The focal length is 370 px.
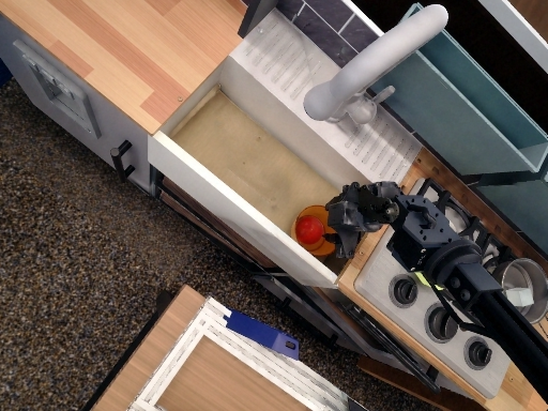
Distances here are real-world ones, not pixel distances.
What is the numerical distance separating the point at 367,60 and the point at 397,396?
3.585 ft

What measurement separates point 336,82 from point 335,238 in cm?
21.7

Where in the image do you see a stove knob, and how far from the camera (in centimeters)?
[401,287], 53.1 centimeters

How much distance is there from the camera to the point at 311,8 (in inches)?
20.68

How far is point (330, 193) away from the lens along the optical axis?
2.138 feet

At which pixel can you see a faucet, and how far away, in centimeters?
(328, 93), 36.0 centimeters

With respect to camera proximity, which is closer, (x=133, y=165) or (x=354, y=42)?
(x=354, y=42)

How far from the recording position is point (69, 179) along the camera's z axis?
3.025 ft

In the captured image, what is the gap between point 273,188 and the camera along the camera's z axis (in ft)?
2.033

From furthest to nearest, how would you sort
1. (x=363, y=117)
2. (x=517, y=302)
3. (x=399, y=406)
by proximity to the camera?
(x=399, y=406) > (x=517, y=302) > (x=363, y=117)

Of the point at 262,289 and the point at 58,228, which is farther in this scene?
the point at 262,289

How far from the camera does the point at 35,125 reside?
0.917m

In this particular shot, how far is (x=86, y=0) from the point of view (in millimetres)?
478

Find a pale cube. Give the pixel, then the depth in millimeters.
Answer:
[519,299], 558 millimeters

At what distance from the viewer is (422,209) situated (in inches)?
13.33

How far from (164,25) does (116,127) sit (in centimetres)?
17.7

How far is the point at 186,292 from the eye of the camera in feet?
1.518

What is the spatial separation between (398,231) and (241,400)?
11.58 inches

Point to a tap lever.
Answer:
(359, 117)

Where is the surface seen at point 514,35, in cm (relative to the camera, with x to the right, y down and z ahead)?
(25.5, -18.0, 39.7)

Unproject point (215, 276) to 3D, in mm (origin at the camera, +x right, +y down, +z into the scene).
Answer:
(-156, 190, 998)
